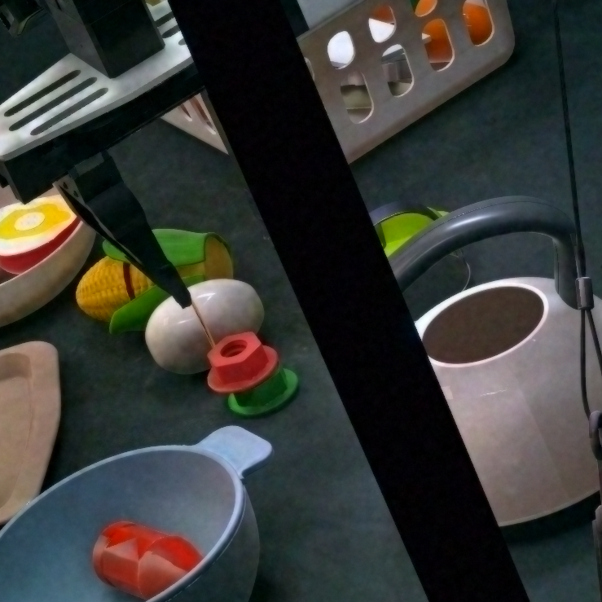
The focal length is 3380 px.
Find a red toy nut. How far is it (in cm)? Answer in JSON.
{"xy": [247, 359], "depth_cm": 153.0}
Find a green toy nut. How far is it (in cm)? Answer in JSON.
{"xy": [275, 384], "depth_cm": 153.8}
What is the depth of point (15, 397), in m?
1.624
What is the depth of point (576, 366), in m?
1.376
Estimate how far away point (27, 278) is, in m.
1.658
